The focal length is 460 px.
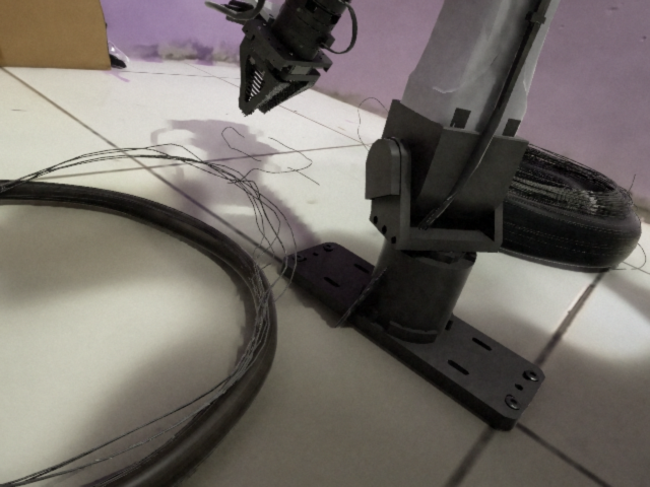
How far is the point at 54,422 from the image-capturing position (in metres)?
0.212

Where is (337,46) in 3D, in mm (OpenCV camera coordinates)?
(30, -462, 1077)

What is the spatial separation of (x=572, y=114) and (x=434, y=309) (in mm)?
693

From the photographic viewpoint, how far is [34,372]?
0.233 m

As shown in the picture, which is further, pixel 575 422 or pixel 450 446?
pixel 575 422

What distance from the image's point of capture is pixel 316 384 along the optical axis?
0.272m

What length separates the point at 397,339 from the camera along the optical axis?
1.014 ft

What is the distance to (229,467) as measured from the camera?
213 millimetres

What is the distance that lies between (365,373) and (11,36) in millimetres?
757

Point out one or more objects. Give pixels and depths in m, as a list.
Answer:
- thin wire ring [225,388]: 0.217 m

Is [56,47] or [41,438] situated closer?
[41,438]

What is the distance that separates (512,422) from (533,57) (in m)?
0.211

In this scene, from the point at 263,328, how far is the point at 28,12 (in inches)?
29.39

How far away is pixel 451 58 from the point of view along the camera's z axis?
0.851 ft

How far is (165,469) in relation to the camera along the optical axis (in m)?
0.183

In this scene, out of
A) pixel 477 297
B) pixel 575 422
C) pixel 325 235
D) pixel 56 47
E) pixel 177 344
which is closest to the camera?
pixel 177 344

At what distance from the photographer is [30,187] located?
0.362 meters

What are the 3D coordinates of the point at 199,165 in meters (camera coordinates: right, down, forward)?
(-0.144, -0.089, 0.528)
